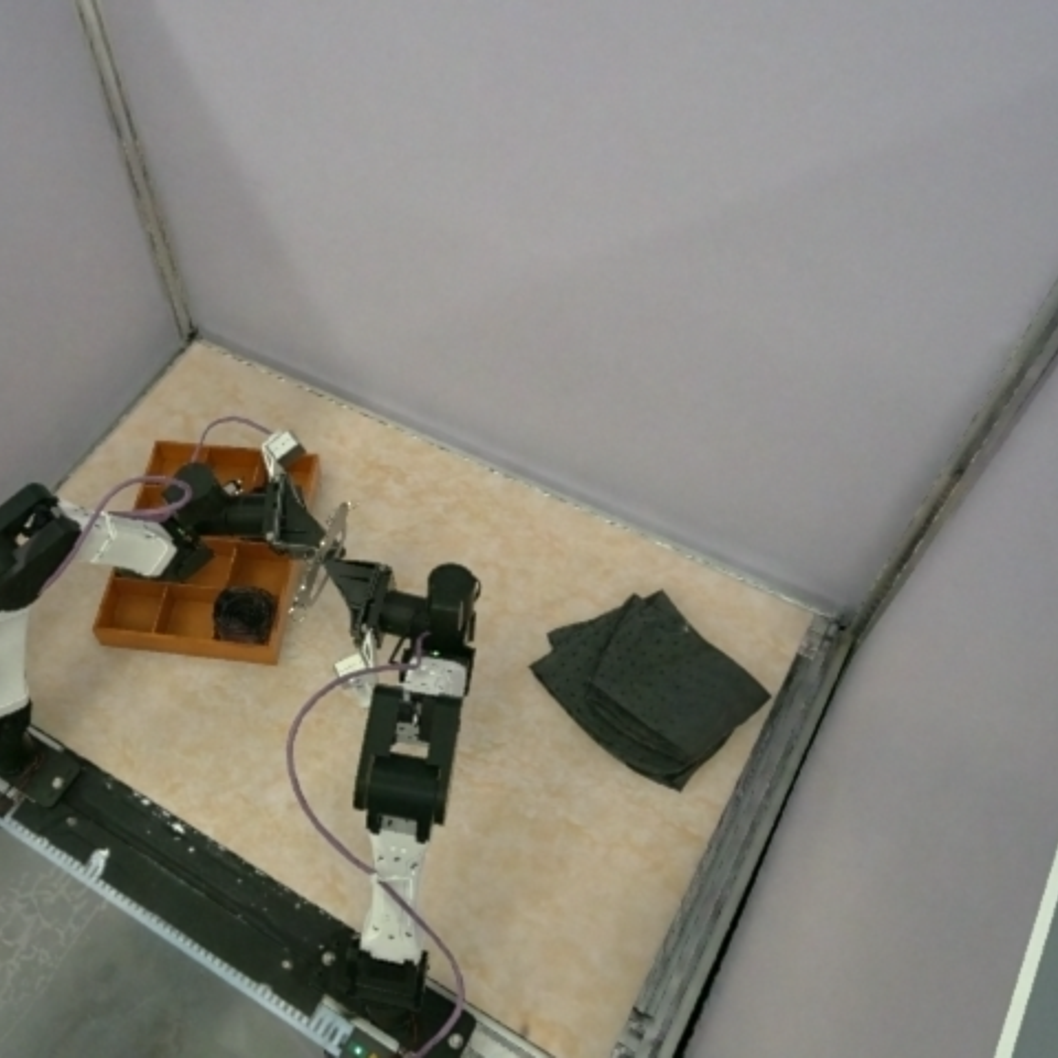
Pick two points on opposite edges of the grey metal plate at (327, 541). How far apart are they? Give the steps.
Real size ≈ 14.6 cm
Endpoints: (298, 608), (345, 503)
Apparent size = √((345 - 298)² + (608 - 503)²) = 115 px
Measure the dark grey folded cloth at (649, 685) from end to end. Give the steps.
Real size ≈ 24.8 cm
Endpoints: (582, 621), (718, 750)
Apparent size = √((718 - 582)² + (750 - 621)²) = 187 px
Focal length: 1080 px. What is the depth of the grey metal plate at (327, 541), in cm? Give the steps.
Distance = focal length · real size / apparent size = 1080 · 14.6 / 115 = 137.1 cm
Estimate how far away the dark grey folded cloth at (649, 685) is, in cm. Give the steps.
Distance = focal length · real size / apparent size = 1080 · 24.8 / 187 = 143.2 cm
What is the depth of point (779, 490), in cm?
145.8
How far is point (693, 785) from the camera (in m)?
1.411
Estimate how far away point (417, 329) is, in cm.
162.2
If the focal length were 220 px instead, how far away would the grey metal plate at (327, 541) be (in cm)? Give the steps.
Distance = focal length · real size / apparent size = 220 · 14.6 / 115 = 27.9 cm
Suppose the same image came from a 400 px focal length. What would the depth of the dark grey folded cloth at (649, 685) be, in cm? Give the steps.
Distance = focal length · real size / apparent size = 400 · 24.8 / 187 = 53.0 cm
